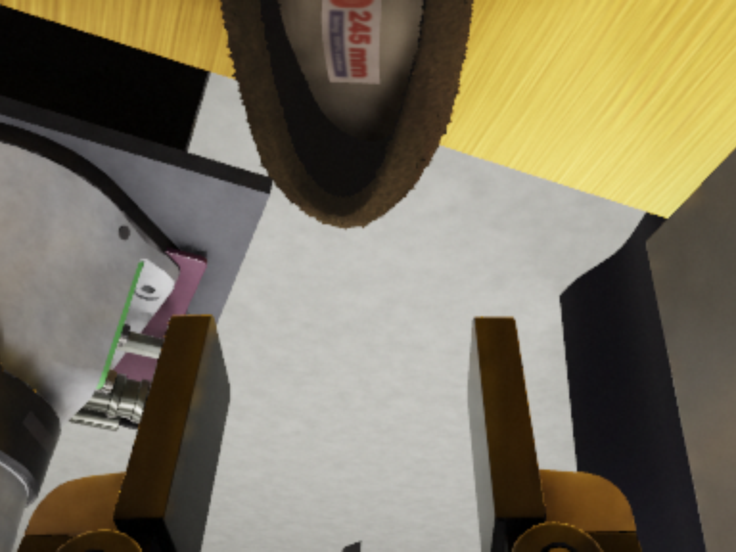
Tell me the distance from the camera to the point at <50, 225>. Around 38.8 cm
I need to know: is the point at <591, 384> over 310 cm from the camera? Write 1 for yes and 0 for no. 0
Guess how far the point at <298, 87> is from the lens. Around 31.6 cm
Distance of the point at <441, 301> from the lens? Around 176.3 cm
